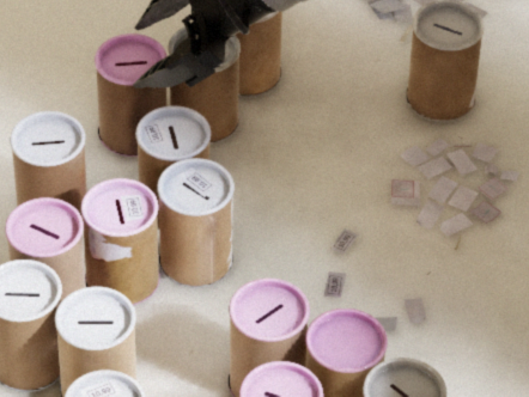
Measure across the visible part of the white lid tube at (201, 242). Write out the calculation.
Actual size ≈ 6.8 cm
Edge pixels: (160, 242), (231, 242)
Size in the image = 231 - 160 = 71 px
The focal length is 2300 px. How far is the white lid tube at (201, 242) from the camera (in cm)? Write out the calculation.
Distance from the camera = focal length × actual size / size in the image = 2300 × 6.8 / 71 = 220.3 cm
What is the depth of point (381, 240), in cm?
225.5
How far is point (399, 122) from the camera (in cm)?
236.9
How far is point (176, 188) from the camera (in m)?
2.171
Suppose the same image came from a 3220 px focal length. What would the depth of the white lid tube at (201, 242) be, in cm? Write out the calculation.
Distance from the camera = focal length × actual size / size in the image = 3220 × 6.8 / 71 = 308.4 cm
